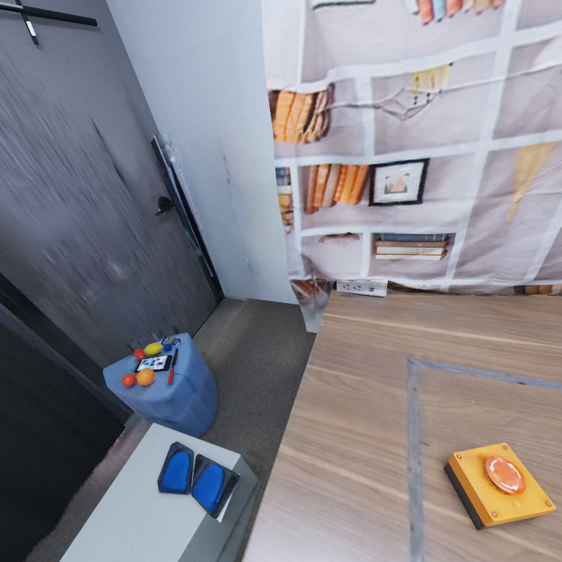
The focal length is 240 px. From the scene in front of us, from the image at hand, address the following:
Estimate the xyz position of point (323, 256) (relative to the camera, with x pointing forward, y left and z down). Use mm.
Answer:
(667, -116, -67)

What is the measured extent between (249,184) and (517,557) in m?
1.598

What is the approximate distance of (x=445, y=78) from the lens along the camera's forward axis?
1.370 ft

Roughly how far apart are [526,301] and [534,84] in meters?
0.468

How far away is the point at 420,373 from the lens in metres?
0.504

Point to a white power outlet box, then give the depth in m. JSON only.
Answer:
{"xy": [366, 287], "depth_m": 0.694}

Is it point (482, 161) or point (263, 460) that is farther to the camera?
point (263, 460)

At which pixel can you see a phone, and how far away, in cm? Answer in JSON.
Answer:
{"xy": [159, 366], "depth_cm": 117.0}

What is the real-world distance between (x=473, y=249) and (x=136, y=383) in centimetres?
136.8

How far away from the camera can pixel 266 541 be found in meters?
0.349

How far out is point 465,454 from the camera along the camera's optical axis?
339mm

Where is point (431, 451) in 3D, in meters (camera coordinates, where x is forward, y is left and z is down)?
(0.399, -0.247, 0.280)

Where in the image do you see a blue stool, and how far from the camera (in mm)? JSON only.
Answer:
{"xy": [194, 396], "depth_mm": 1198}

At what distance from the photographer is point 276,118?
1.663ft

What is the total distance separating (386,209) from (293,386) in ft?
3.942

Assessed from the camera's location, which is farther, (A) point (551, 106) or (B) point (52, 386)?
(B) point (52, 386)

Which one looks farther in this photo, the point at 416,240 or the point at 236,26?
the point at 236,26

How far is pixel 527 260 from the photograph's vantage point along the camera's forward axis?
1.794 ft

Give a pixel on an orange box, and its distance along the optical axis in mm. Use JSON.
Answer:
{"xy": [507, 502], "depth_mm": 296}

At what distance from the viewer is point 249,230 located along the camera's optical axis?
1.722 meters

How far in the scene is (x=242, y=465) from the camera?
0.965m
